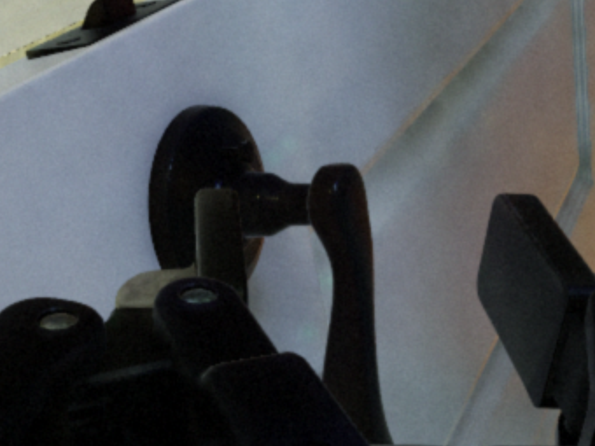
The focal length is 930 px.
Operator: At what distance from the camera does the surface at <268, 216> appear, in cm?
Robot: 29.0 centimetres.
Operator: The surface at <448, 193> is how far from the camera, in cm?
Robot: 55.5 centimetres.
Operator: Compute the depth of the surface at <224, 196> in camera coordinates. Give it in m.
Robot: 0.159 metres.
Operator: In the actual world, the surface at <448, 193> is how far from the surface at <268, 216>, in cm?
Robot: 28.3 centimetres.
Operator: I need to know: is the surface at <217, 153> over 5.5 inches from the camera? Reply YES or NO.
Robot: YES.
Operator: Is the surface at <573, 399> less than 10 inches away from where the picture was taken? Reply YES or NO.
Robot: YES.
